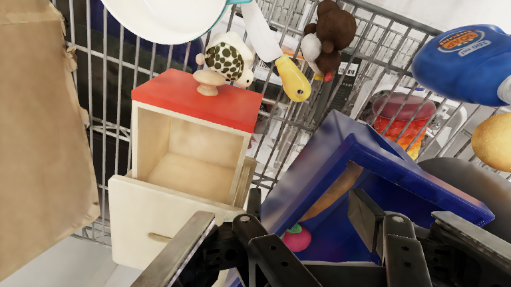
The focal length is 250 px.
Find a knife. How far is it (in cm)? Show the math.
Pixel: (294, 80)
Endpoints: (261, 59), (280, 47)
Apparent size = sqrt((280 - 261)**2 + (59 - 47)**2) = 22 px
Real size ~ 2.4 cm
Depth = focal length * real size / apparent size = 250 * 2.4 / 22 = 27.3 cm
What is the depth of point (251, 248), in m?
0.096
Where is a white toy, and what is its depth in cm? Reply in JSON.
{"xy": [224, 52], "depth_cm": 26.3}
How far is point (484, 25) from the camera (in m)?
0.218
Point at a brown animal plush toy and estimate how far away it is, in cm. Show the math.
Pixel: (337, 31)
Endpoints: (311, 68), (342, 9)
Apparent size = sqrt((342 - 311)**2 + (68 - 9)**2) = 67 px
Real size ~ 6.0 cm
Depth = focal length * real size / apparent size = 250 * 6.0 / 67 = 22.4 cm
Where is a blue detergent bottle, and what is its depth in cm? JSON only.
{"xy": [448, 56], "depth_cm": 21.4}
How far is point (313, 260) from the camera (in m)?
0.376
